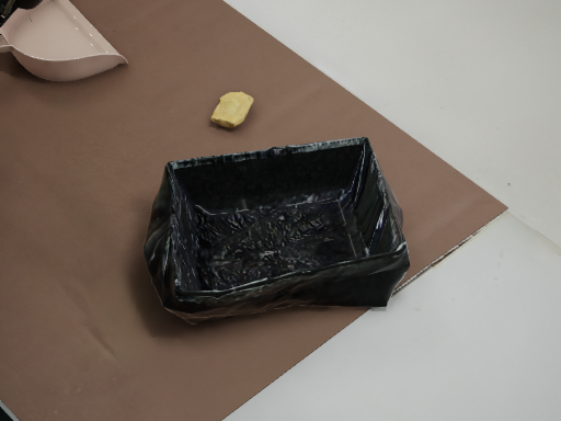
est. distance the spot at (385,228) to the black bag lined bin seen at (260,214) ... 0.21 m
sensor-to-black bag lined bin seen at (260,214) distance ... 2.44 m
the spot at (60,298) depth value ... 2.36 m
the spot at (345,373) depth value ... 2.27 m
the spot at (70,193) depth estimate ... 2.51 m
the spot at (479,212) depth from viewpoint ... 2.47 m
